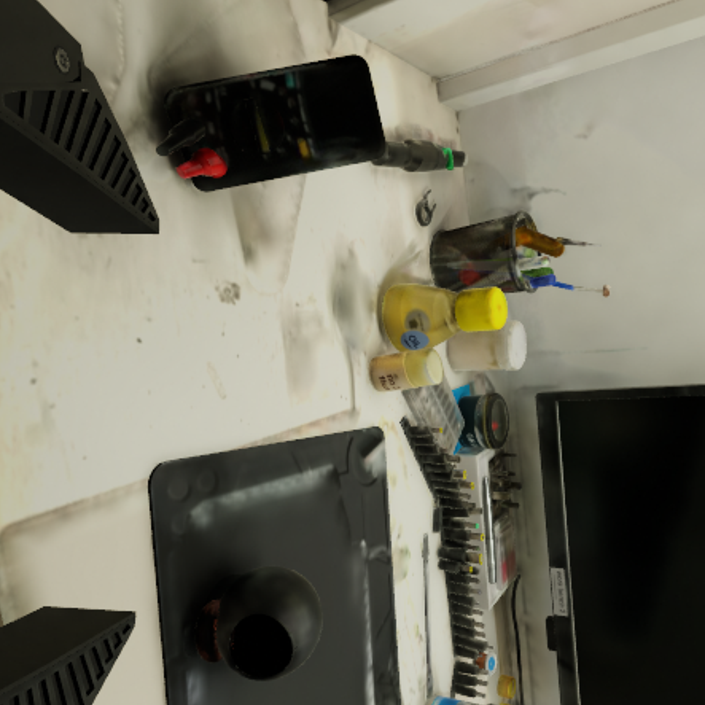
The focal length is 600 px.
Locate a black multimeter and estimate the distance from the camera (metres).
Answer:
[260, 144], 0.402 metres

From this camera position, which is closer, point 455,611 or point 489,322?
point 489,322

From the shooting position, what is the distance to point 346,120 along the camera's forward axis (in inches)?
16.12

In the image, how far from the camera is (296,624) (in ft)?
1.193

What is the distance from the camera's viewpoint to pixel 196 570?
1.278 ft

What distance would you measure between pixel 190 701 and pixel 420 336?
0.362 metres

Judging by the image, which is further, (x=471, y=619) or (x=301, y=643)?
(x=471, y=619)

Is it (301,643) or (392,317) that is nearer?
(301,643)

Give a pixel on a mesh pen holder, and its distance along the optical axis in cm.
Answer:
(486,244), 64.7 cm

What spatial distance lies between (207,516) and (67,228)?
264mm

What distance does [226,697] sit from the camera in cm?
40.0

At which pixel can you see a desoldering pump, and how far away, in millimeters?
(406, 155), 609 millimeters

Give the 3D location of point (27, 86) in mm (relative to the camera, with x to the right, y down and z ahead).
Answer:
(-64, -52, 128)

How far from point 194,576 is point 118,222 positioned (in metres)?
0.284

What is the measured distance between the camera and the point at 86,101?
0.147 m

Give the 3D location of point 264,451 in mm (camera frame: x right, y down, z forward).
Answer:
(-65, 75, 449)

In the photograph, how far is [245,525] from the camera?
1.402 feet

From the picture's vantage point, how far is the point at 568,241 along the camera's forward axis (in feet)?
2.039

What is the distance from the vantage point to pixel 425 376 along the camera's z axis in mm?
545

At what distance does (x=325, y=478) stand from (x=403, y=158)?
0.324 meters
